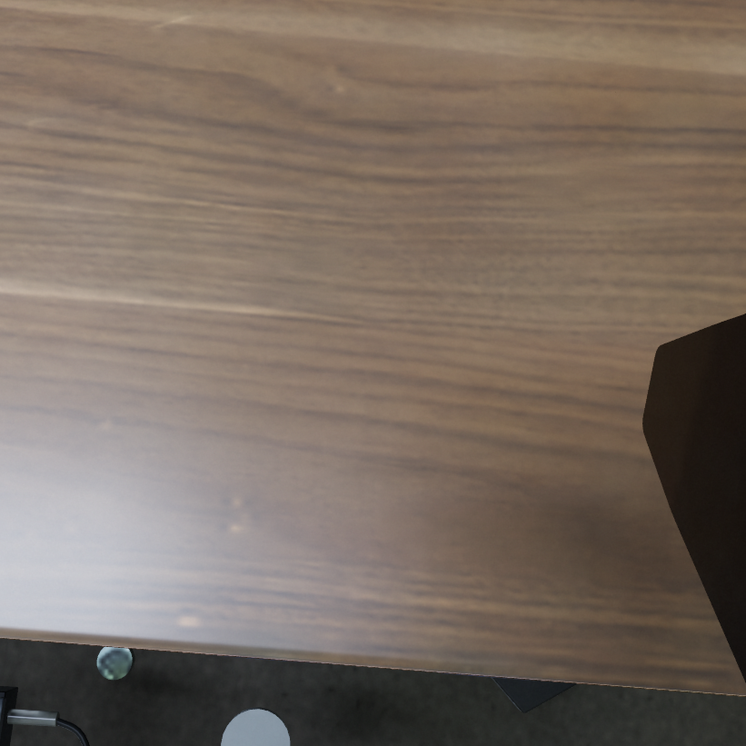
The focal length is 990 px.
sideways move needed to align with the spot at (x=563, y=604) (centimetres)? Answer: right 6.7 cm
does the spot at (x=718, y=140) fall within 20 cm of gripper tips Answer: no
